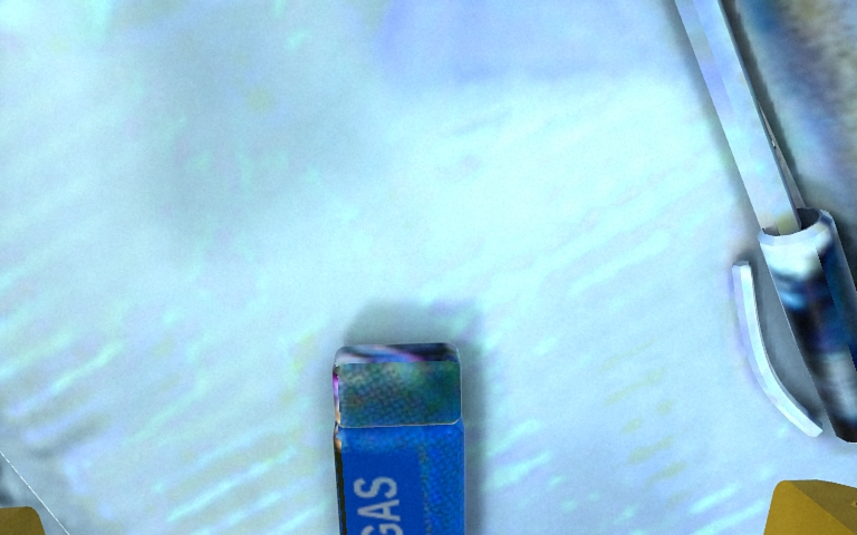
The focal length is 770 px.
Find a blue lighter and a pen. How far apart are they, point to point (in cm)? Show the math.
Blue lighter: at (410, 398), depth ≈ 12.0 cm
Pen: at (699, 17), depth ≈ 10.7 cm
Offset across the image ≈ 6.9 cm
Depth offset = 12.0 − 10.7 = 1.3 cm
Distance = √(offset across the image² + depth offset²) = √(6.9² + 1.3²) = 7.0 cm
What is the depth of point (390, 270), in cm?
12.4
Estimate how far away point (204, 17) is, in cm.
11.0
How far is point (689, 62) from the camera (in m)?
0.114
